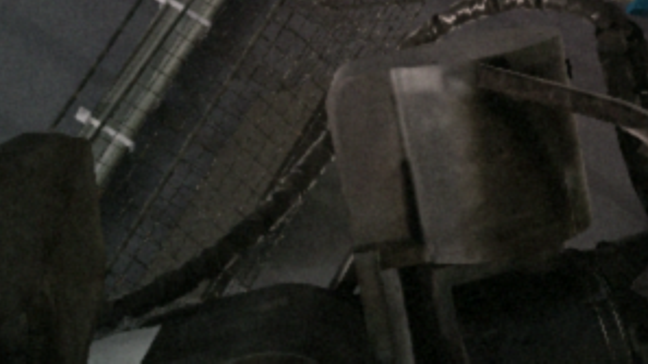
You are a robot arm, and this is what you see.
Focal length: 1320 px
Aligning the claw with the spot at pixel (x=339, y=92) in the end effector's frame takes 3 centimeters to the left and 12 centimeters down.
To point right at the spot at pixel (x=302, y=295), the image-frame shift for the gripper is down.
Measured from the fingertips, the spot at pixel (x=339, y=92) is 28 centimeters away.
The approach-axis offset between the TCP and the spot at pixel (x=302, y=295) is 26 centimeters.
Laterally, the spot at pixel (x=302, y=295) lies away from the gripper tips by 5 centimeters to the left.
